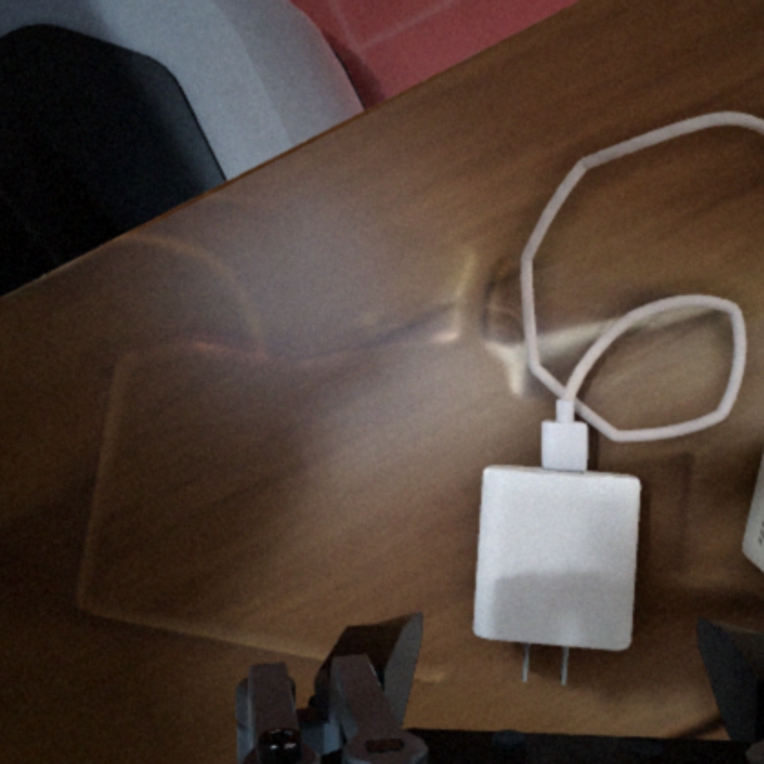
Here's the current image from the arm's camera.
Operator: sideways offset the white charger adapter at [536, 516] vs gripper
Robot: Close to 0.005 meters to the left.
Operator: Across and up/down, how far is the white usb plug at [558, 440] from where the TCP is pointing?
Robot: 0.002 meters to the right and 0.038 meters up.
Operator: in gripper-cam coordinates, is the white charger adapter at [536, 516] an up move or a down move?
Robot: Up from the camera's view.
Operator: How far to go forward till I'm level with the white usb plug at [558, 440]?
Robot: 0.068 meters from the fingertips.
